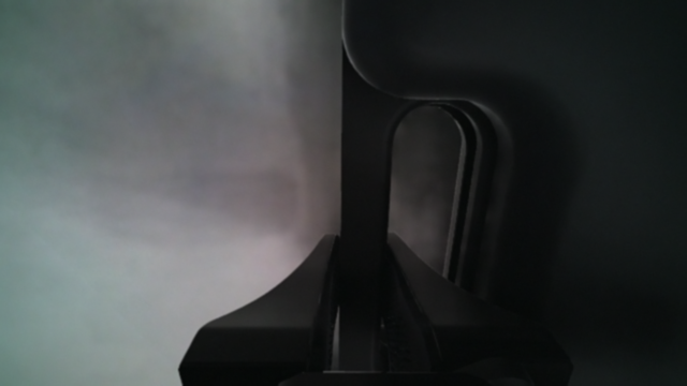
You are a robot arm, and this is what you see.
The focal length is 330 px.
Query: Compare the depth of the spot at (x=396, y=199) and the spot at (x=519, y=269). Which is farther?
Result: The spot at (x=396, y=199).
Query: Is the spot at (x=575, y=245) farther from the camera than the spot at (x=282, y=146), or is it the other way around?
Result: The spot at (x=282, y=146).
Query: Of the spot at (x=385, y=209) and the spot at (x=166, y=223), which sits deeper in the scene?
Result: The spot at (x=166, y=223).
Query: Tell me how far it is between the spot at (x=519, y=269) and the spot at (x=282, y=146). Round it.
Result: 0.09 m.
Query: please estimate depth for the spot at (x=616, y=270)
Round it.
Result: 0.07 m.
